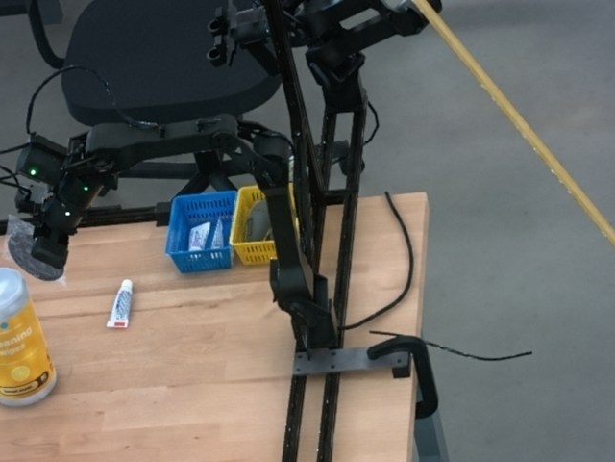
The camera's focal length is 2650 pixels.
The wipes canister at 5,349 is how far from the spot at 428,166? 191 centimeters
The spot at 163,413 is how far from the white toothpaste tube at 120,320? 25 centimeters
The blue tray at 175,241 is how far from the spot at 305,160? 28 centimeters
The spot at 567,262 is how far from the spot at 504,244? 15 centimeters
